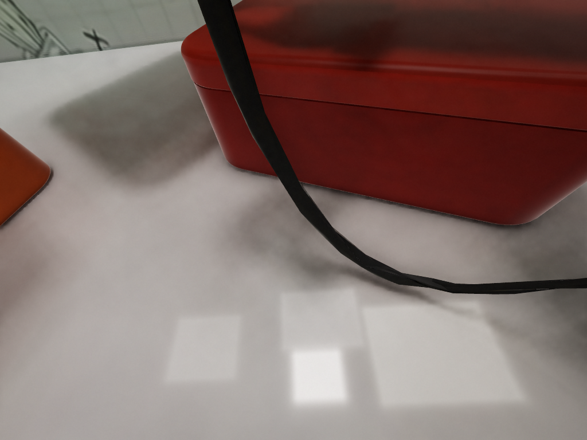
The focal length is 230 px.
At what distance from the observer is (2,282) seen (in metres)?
0.12

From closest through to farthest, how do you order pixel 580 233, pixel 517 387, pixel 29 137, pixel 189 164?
pixel 517 387, pixel 580 233, pixel 189 164, pixel 29 137

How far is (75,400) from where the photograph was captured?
84 mm

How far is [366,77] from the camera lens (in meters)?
0.08

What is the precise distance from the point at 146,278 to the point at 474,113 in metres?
0.15

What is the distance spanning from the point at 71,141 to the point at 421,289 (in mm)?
265

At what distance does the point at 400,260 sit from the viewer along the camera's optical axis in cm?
10.3

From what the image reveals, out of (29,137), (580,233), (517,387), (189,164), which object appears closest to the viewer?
(517,387)

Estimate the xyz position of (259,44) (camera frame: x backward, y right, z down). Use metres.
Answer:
(-0.093, -0.014, -0.071)

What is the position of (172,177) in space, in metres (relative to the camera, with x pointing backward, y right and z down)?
(-0.148, -0.079, -0.028)

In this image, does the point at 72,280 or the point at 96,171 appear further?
the point at 96,171

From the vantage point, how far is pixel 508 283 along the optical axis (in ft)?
0.21

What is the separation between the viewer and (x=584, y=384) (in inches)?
2.91

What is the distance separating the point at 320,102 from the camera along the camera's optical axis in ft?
0.30

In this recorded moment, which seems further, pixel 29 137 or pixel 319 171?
pixel 29 137

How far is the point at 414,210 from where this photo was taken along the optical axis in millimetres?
117

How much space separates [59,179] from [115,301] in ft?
0.38

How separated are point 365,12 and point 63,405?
201 mm

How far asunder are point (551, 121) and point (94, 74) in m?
0.38

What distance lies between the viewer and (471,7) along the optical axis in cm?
9.6

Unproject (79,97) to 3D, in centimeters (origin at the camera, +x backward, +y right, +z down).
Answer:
(-22.8, -21.4, -12.3)

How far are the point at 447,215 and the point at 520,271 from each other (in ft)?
0.12
